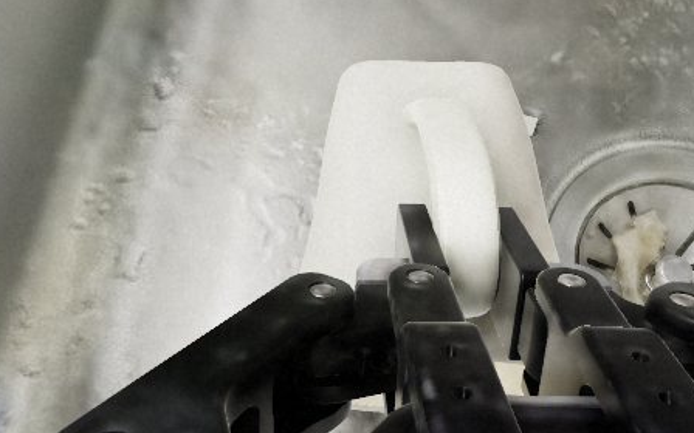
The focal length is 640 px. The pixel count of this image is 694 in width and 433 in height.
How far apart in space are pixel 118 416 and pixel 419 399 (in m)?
0.04

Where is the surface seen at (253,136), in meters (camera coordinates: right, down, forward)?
(-0.044, -0.038, 0.295)

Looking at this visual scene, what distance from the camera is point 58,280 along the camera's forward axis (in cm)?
25.7

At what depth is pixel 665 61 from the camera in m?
0.31

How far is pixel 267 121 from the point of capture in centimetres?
29.8

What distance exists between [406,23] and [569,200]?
11.5cm

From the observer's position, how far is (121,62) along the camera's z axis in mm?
290

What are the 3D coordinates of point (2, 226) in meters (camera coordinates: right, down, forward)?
(-0.125, 0.003, 0.229)

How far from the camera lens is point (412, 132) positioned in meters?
0.20

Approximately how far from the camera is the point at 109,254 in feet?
0.89

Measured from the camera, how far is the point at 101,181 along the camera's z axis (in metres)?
0.28

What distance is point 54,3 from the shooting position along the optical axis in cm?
24.3

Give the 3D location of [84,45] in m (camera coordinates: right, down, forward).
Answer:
(-0.113, -0.074, 0.269)

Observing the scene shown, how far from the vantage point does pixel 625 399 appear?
86 millimetres
